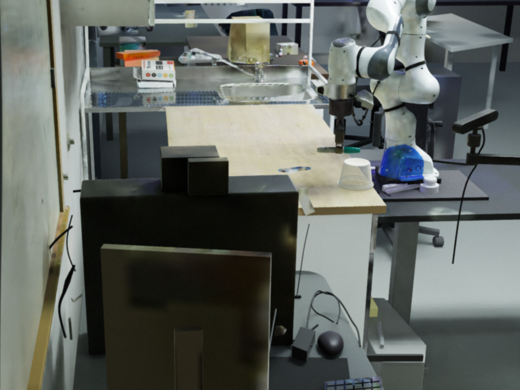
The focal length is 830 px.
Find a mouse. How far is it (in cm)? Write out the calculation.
Position in the image: (326, 344)
Edges: (317, 343), (343, 343)
Apparent span = 343 − 317 = 26 px
True span ≈ 6.6 cm
Distance from the camera = focal length × true span / apparent span = 830 × 6.6 / 26 = 210.7 cm
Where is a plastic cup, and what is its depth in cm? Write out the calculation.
Position in the image: (358, 168)
Edges: (341, 174), (371, 174)
Apparent span = 371 − 341 = 30 px
True span ≈ 9.7 cm
Distance from the camera = focal length × true span / apparent span = 830 × 9.7 / 30 = 268.4 cm
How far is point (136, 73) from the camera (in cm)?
400.0
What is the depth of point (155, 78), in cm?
396.0
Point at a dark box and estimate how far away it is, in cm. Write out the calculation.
Position in the image: (199, 173)
Edges: (187, 176), (228, 176)
Apparent span = 228 − 187 = 41 px
True span ≈ 9.4 cm
Distance from the camera = focal length × true span / apparent span = 830 × 9.4 / 41 = 190.3 cm
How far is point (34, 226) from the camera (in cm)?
172.8
